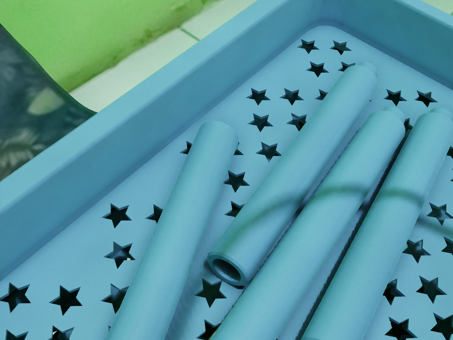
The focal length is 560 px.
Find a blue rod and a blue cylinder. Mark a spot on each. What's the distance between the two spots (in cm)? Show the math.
Blue rod: at (362, 277), depth ≈ 20.6 cm
Blue cylinder: at (157, 303), depth ≈ 19.5 cm
Gap across the image ≈ 7.4 cm
Depth gap = 20.6 - 19.5 = 1.1 cm
Straight-line distance = √(gap across the image² + depth gap²) = √(7.4² + 1.1²) = 7.5 cm
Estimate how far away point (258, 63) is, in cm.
29.5
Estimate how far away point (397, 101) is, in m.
0.338
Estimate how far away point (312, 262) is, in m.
0.211
